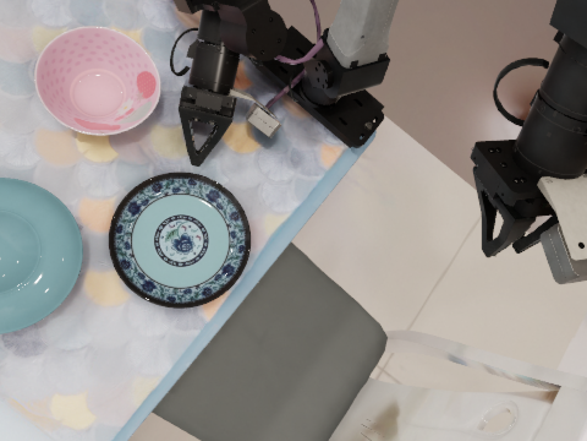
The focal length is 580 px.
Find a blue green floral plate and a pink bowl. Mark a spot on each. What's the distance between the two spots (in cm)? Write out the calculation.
Blue green floral plate: pixel (168, 214), depth ≈ 77.6 cm
Pink bowl: pixel (124, 93), depth ≈ 78.6 cm
Difference in the image plane ≈ 17.5 cm
Depth difference = 78.6 − 77.6 = 1.0 cm
Total distance = √(difference in the image plane² + depth difference²) = √(17.5² + 1.0²) = 17.5 cm
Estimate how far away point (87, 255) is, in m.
0.741
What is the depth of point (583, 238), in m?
0.414
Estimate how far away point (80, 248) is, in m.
0.687
